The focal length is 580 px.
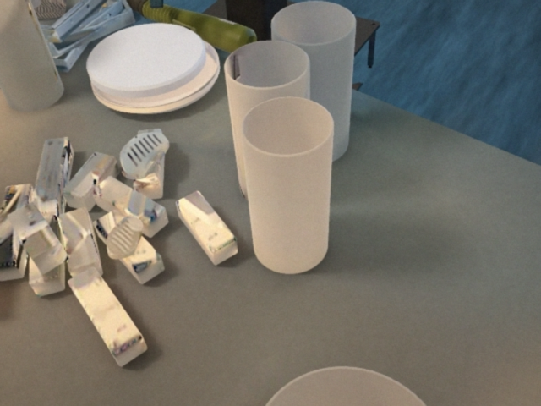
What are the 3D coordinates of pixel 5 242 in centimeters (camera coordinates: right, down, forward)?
(-28.3, 4.2, 62.4)

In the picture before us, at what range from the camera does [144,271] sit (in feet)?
1.956

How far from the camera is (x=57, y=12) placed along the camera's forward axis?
0.997 metres

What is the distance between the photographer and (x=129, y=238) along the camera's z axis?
61.1 centimetres

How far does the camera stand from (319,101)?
2.123ft

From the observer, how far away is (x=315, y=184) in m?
0.519

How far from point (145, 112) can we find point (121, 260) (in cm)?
23.9

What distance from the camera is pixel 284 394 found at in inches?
13.71

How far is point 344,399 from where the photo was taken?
0.382 metres

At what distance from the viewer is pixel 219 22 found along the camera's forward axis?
0.879 meters

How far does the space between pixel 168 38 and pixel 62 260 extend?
405 mm

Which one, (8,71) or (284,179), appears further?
(8,71)

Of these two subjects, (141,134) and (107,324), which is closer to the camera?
(107,324)

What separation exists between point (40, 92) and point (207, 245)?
1.255 feet

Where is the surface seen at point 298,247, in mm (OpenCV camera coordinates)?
(28, 44, 577)

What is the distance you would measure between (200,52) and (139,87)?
0.109 meters

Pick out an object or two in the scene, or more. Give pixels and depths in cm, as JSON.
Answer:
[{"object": "slotted oval disc", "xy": [152, 150], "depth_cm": 70.2}, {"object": "round white cover", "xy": [157, 47], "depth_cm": 84.3}, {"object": "white tube", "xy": [290, 125], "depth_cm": 56.1}]

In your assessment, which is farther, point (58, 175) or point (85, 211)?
point (58, 175)
